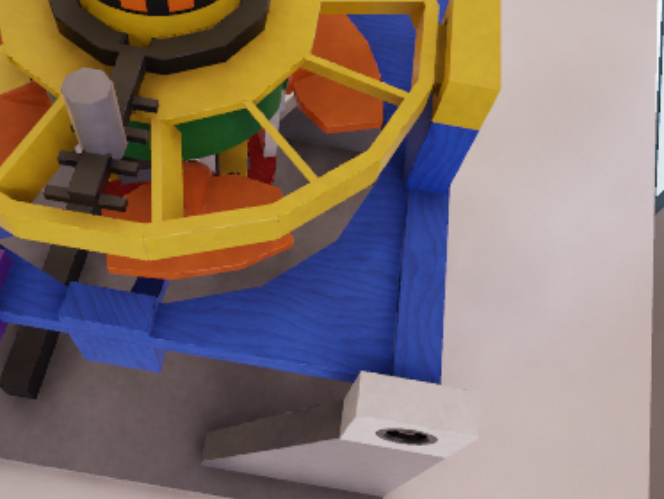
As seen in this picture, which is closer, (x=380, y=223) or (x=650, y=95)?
(x=380, y=223)

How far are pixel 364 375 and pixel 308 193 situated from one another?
0.076 m

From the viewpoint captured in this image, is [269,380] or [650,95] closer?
[269,380]

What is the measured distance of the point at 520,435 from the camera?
42.1 centimetres

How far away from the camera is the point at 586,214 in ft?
1.712

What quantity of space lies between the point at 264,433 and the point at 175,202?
6.10 inches

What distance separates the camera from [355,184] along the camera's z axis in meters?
0.226

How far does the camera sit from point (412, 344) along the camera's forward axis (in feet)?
0.848

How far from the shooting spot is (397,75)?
338 millimetres

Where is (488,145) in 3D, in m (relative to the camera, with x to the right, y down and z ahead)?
(0.133, -0.088, 0.543)

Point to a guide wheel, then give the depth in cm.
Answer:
(40,150), 21.1 cm

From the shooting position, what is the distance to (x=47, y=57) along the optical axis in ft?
0.742

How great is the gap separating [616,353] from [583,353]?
0.026 meters

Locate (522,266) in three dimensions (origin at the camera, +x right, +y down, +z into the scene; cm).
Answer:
(14.7, 1.3, 48.8)

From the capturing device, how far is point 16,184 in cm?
20.4

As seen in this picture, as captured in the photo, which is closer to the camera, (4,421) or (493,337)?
(4,421)

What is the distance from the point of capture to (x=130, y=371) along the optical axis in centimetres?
39.5

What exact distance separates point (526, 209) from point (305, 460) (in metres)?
0.297
